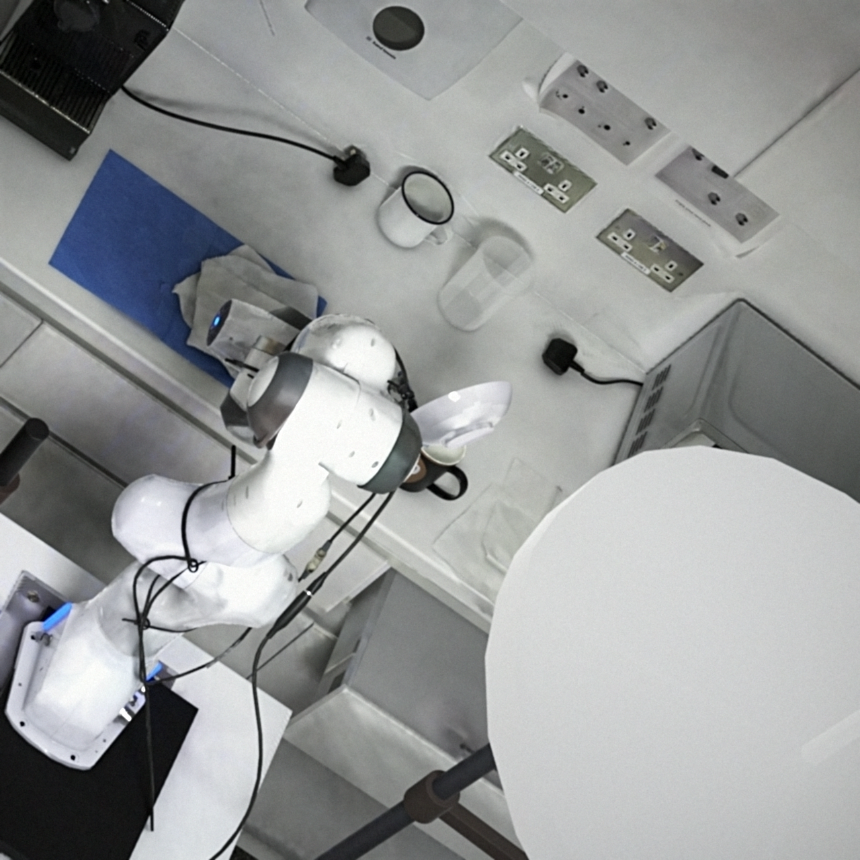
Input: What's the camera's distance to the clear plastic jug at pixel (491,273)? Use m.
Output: approx. 4.89 m
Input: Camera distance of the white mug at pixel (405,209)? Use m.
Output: approx. 4.84 m
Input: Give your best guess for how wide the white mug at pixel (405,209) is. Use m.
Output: approx. 0.11 m
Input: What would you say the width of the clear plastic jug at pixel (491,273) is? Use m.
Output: approx. 0.09 m
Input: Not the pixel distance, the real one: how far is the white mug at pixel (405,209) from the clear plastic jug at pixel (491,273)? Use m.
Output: approx. 0.17 m
